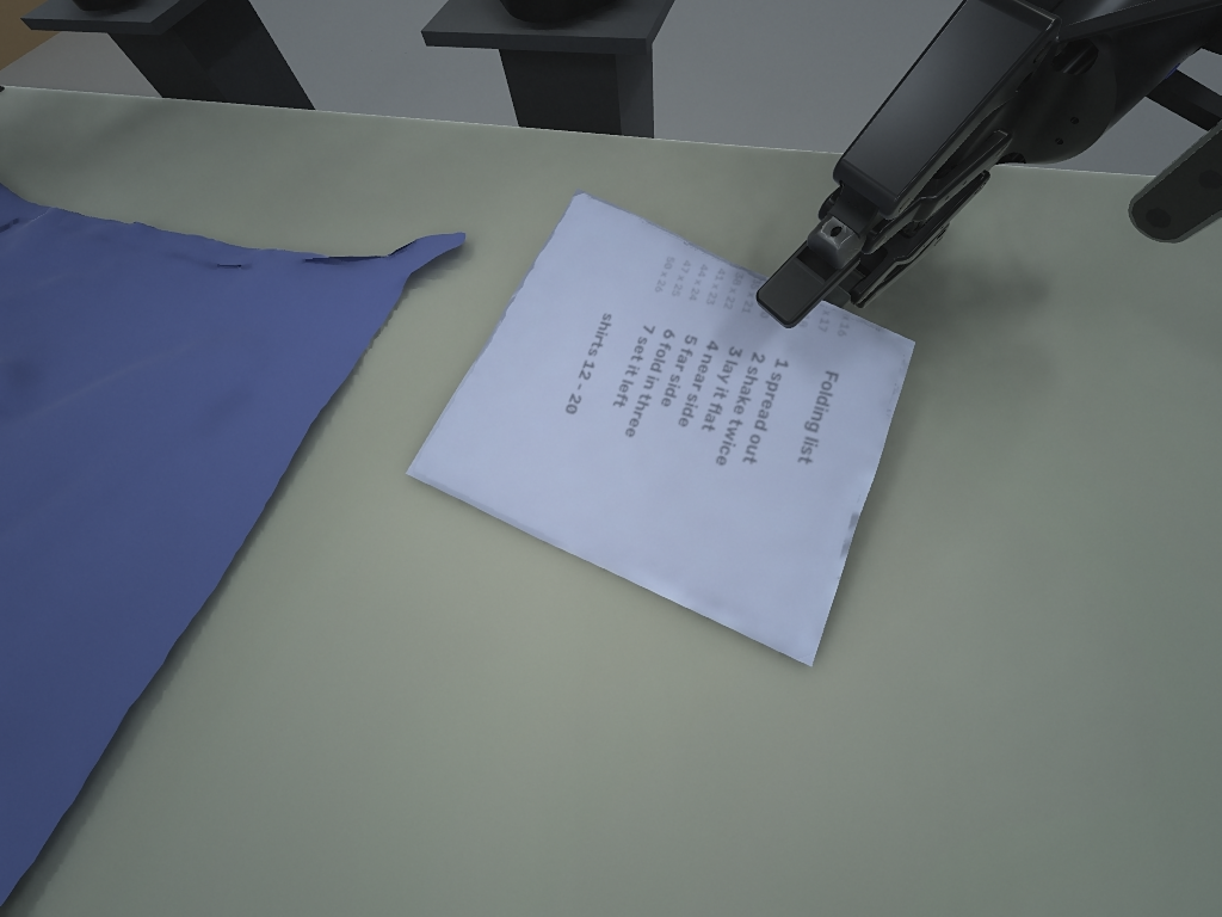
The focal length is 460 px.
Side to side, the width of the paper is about 206 mm.
